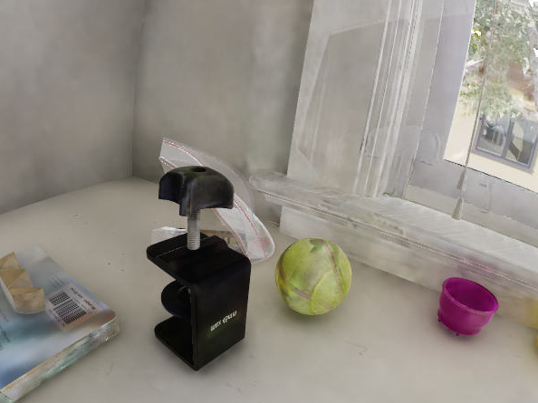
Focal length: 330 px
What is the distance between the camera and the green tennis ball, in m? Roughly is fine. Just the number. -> 0.24
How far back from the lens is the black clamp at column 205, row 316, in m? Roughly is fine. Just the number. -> 0.18
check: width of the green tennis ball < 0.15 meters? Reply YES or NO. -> YES
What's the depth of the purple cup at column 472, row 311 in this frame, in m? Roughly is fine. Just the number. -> 0.25
